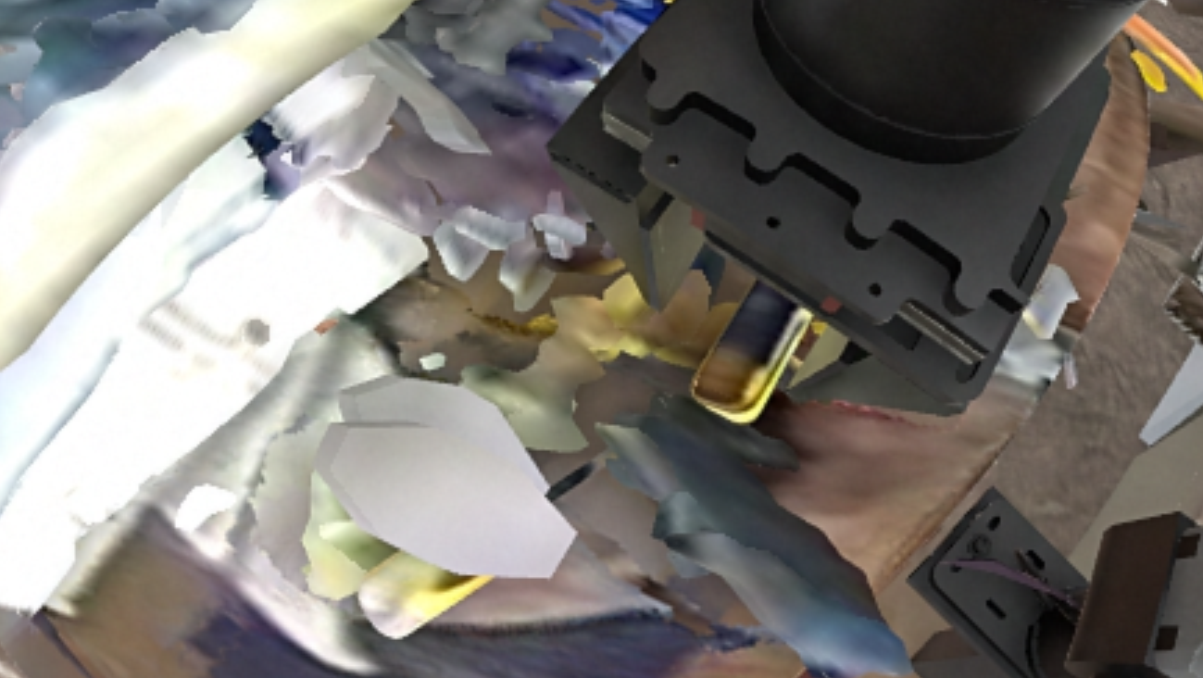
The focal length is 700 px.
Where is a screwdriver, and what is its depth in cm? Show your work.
Pixel: (779, 320)
Edge pixels: (719, 335), (781, 372)
Span in pixels = √((781 − 719)² + (372 − 335)²) = 72 px
Real span ≈ 2.2 cm
Depth = focal length × real span ÷ span in pixels = 700 × 2.2 ÷ 72 = 21.4 cm
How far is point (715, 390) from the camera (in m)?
0.204
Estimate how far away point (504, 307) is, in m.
0.240
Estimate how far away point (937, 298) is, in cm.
11.2
